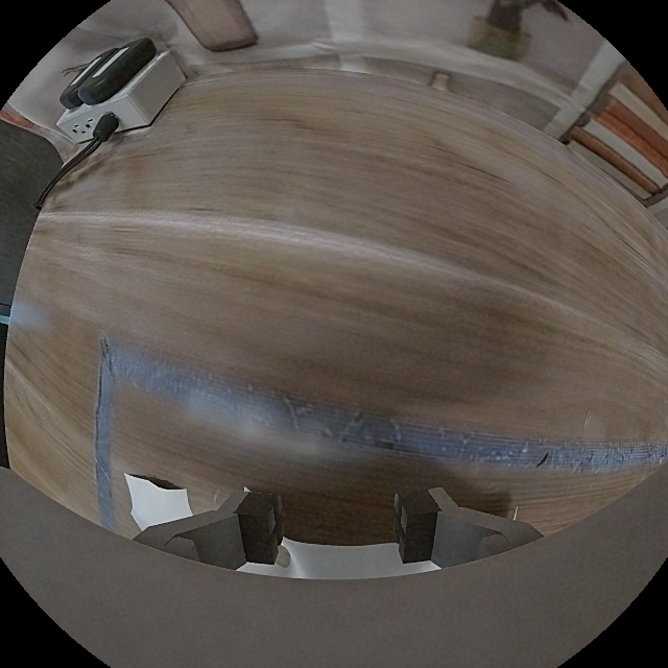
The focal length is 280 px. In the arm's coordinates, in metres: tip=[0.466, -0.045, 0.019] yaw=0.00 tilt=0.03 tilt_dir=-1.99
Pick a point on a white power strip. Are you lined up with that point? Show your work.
White power strip: pixel (157, 79)
Where the gripper would land: (340, 451)
Offset right in the image ≈ -0.153 m
Offset up in the image ≈ 0.288 m
Image right, in the arm's axes = (cos(yaw), sin(yaw)) = (cos(0.00), sin(0.00)) = (1.000, 0.000)
Image up, in the arm's axes = (-sin(yaw), cos(yaw)) = (0.000, 1.000)
Move = offset right · image right + offset up · image up = -0.153 · (1.000, 0.000) + 0.288 · (0.000, 1.000) = (-0.153, 0.288) m
Goal = tip + move = (0.466, -0.045) + (-0.153, 0.288) = (0.313, 0.243) m
Distance to move = √((-0.153)² + 0.288²) = 0.326 m
Lined up (within 0.02 m)? 0.326 ≥ 0.02, so no
